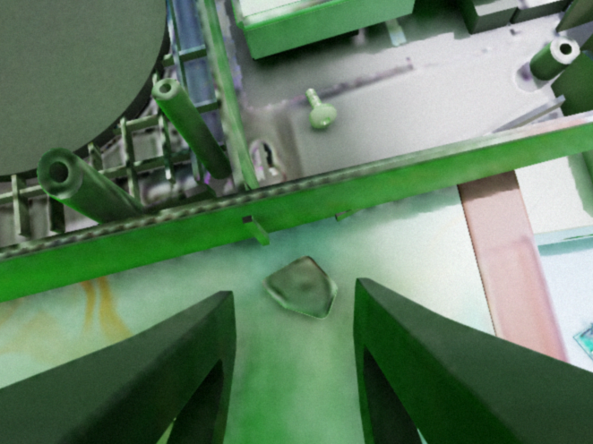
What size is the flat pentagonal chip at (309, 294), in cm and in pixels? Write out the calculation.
Actual size ≈ 1.7 cm
Endpoints: (282, 267), (328, 314)
Apparent size = sqrt((328 - 282)^2 + (314 - 267)^2) = 66 px
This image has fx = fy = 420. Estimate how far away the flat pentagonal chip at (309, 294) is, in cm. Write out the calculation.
Depth = focal length * actual size / apparent size = 420 * 1.7 / 66 = 10.8 cm
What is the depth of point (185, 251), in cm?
10.7
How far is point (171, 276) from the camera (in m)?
0.115
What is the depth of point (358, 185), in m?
0.084
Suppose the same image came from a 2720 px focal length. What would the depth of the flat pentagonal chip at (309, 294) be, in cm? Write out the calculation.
Depth = focal length * actual size / apparent size = 2720 * 1.7 / 66 = 70.1 cm
